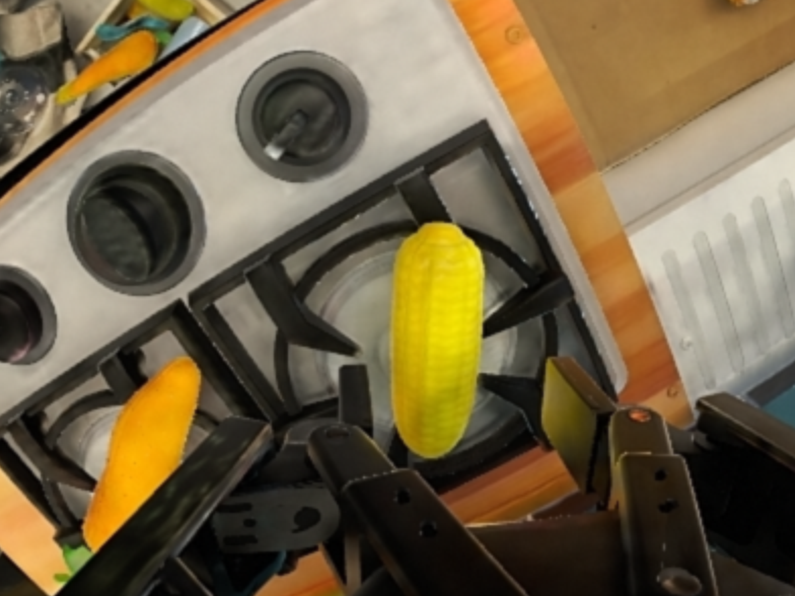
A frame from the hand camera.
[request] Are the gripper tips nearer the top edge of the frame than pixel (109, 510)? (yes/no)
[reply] Yes.
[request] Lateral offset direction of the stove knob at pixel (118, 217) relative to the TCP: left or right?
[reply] Left.
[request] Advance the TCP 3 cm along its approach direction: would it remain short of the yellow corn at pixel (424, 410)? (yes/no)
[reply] yes
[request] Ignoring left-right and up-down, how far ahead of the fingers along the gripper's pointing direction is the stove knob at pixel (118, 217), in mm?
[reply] I'd say 61 mm.
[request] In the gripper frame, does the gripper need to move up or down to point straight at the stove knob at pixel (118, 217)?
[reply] Move the gripper up.
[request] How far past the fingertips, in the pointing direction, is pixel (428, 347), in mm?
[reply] Around 37 mm to go.
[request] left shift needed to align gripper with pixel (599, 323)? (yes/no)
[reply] no
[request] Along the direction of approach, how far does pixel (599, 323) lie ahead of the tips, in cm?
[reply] 8.8 cm.
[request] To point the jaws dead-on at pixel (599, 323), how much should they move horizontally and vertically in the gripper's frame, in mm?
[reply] The gripper should go 79 mm to the right and 11 mm down.
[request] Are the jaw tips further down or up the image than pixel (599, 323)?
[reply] The jaw tips are further down in the image.
